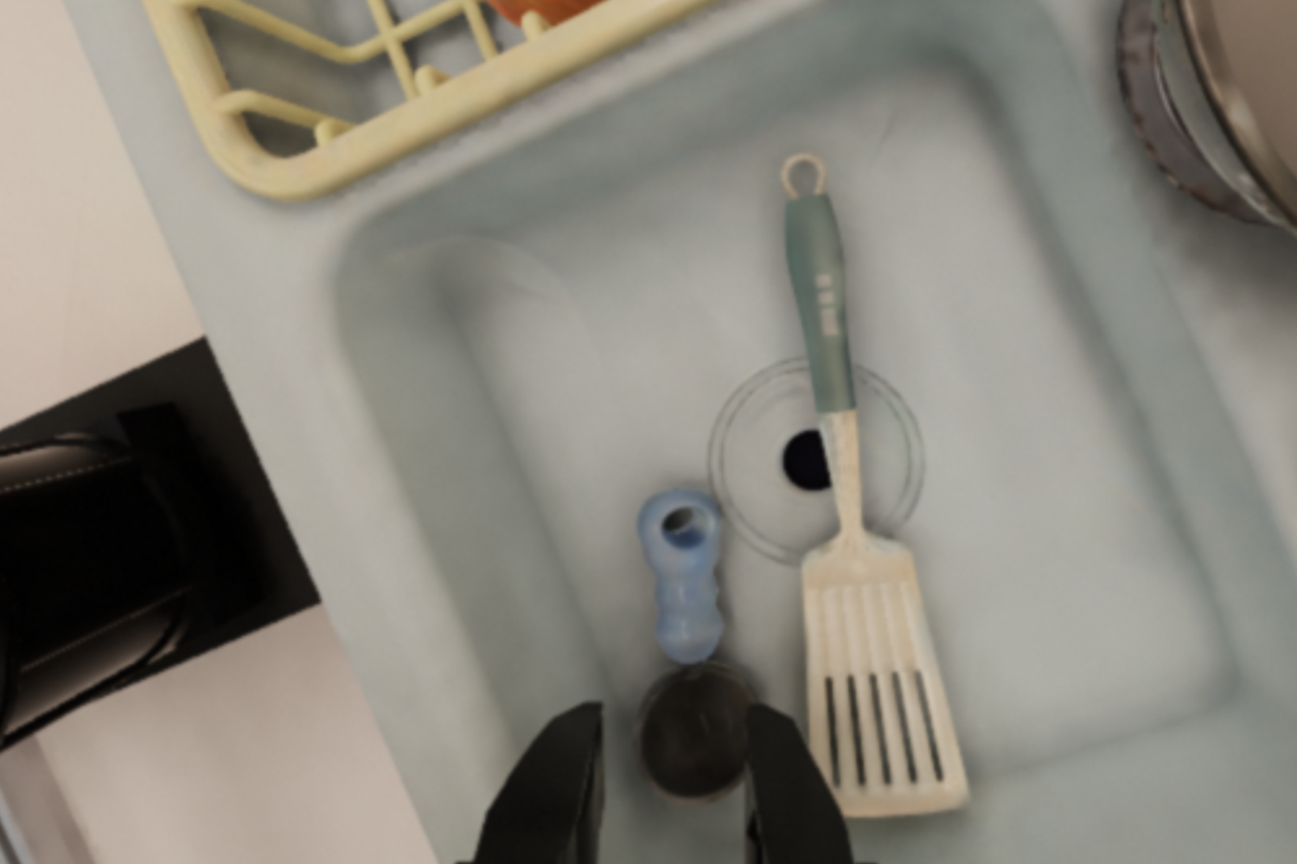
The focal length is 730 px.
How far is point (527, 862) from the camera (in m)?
0.112
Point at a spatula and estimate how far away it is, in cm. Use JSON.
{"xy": [849, 579], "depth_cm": 21.1}
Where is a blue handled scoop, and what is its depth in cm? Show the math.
Location: (699, 764)
Edge pixels: (695, 806), (699, 490)
Apparent size = √((699 − 695)² + (806 − 490)²) = 316 px
True size ≈ 8.9 cm
Distance = focal length × true size / apparent size = 730 × 8.9 / 316 = 20.6 cm
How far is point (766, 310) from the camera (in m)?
0.210
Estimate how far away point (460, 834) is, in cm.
16.9
